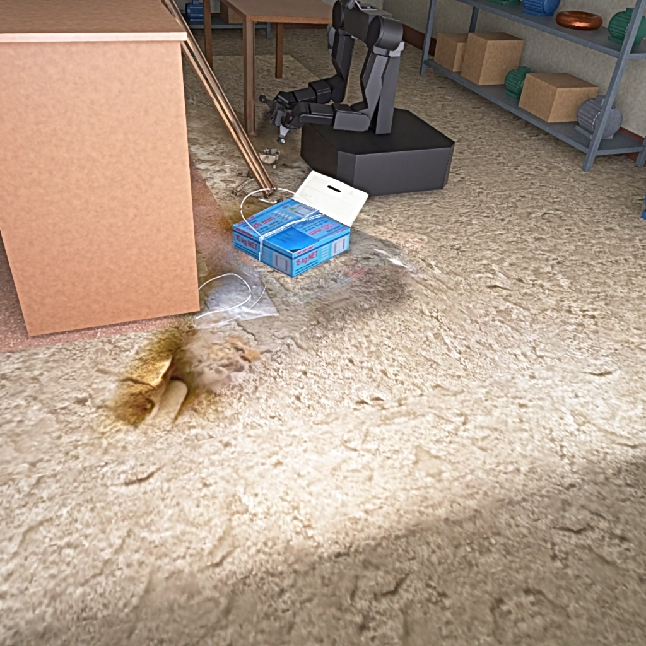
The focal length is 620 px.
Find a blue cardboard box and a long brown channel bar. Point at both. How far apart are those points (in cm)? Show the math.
Blue cardboard box: at (269, 241), depth ≈ 236.5 cm
Long brown channel bar: at (224, 100), depth ≈ 261.5 cm
Gap across the image ≈ 66.4 cm
Depth gap = 261.5 - 236.5 = 25.0 cm
Total distance = √(gap across the image² + depth gap²) = √(66.4² + 25.0²) = 71.0 cm
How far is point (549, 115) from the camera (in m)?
3.711
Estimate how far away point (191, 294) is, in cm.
204.7
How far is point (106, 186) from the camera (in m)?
1.742
